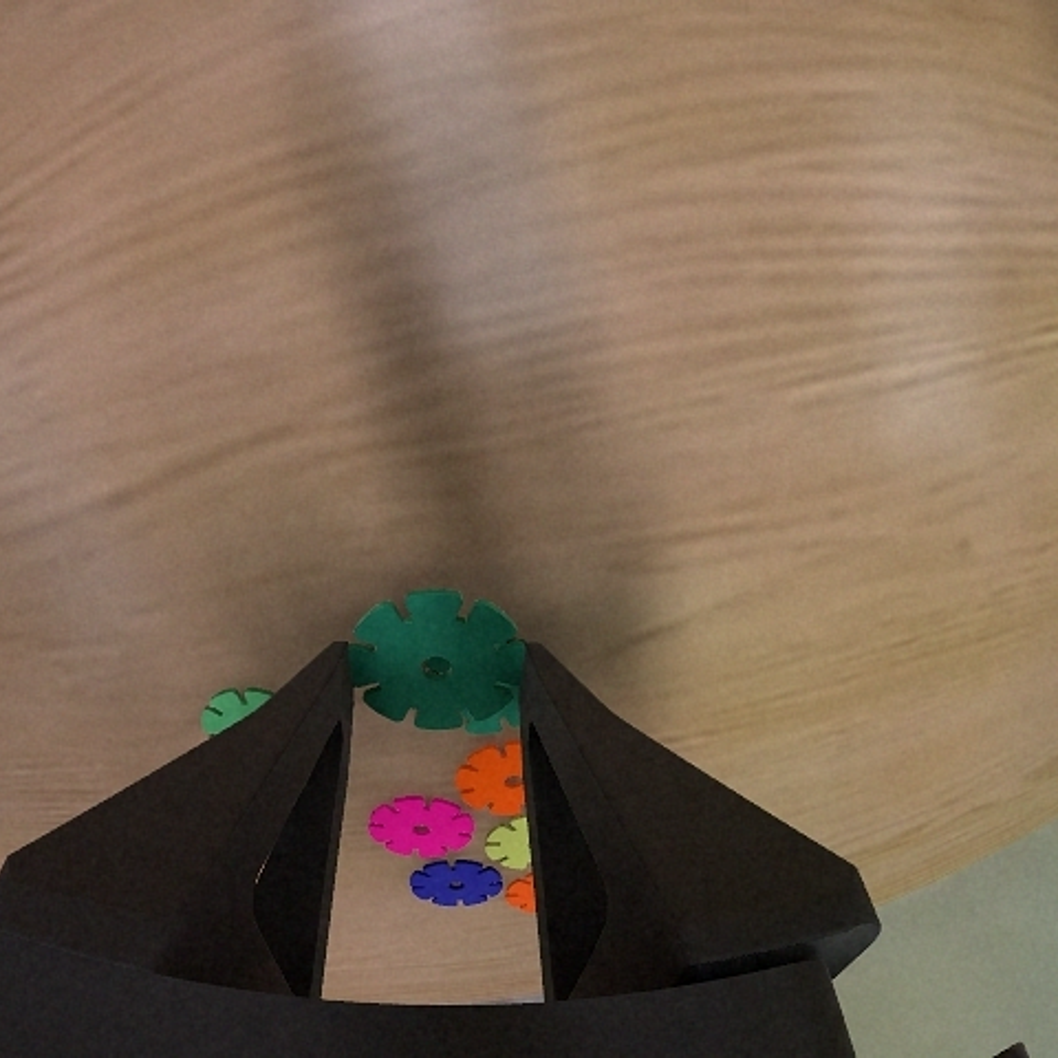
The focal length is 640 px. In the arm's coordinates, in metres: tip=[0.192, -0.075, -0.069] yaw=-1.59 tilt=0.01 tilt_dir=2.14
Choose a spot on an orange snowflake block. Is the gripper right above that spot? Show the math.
Orange snowflake block: at (488, 781)
Spot straight below the gripper: (438, 584)
Gap right in the image ≈ 0.014 m
Gap up in the image ≈ -0.066 m
Image right, in the arm's axes = (cos(yaw), sin(yaw)) = (cos(-1.59), sin(-1.59)) = (-0.019, -1.000)
Image up, in the arm's axes = (-sin(yaw), cos(yaw)) = (1.000, -0.019)
Move = gap right × image right + gap up × image up = 0.014 × (-0.019, -1.000) + (-0.066) × (1.000, -0.019) = (-0.066, -0.013) m
Goal = tip + move = (0.192, -0.075) + (-0.066, -0.013) = (0.126, -0.088) m
Distance to move = √((-0.066)² + (-0.013)²) = 0.067 m
Lined up (within 0.02 m)? 0.067 ≥ 0.02, so no
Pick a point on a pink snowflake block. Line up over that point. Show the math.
Pink snowflake block: at (397, 821)
Spot straight below the gripper: (438, 584)
Gap right in the image ≈ -0.012 m
Gap up in the image ≈ -0.086 m
Image right, in the arm's axes = (cos(yaw), sin(yaw)) = (cos(-1.59), sin(-1.59)) = (-0.019, -1.000)
Image up, in the arm's axes = (-sin(yaw), cos(yaw)) = (1.000, -0.019)
Move = gap right × image right + gap up × image up = -0.012 × (-0.019, -1.000) + (-0.086) × (1.000, -0.019) = (-0.086, 0.014) m
Goal = tip + move = (0.192, -0.075) + (-0.086, 0.014) = (0.106, -0.061) m
Distance to move = √((-0.086)² + 0.014²) = 0.087 m
Lined up already (within 0.02 m)? 0.087 ≥ 0.02, so no
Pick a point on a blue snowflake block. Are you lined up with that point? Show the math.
Blue snowflake block: at (441, 876)
Spot straight below the gripper: (438, 584)
Gap right in the image ≈ 0.001 m
Gap up in the image ≈ -0.120 m
Image right, in the arm's axes = (cos(yaw), sin(yaw)) = (cos(-1.59), sin(-1.59)) = (-0.019, -1.000)
Image up, in the arm's axes = (-sin(yaw), cos(yaw)) = (1.000, -0.019)
Move = gap right × image right + gap up × image up = 0.001 × (-0.019, -1.000) + (-0.120) × (1.000, -0.019) = (-0.120, 0.001) m
Goal = tip + move = (0.192, -0.075) + (-0.120, 0.001) = (0.072, -0.074) m
Distance to move = √((-0.120)² + 0.001²) = 0.120 m
Lined up (within 0.02 m)? 0.120 ≥ 0.02, so no
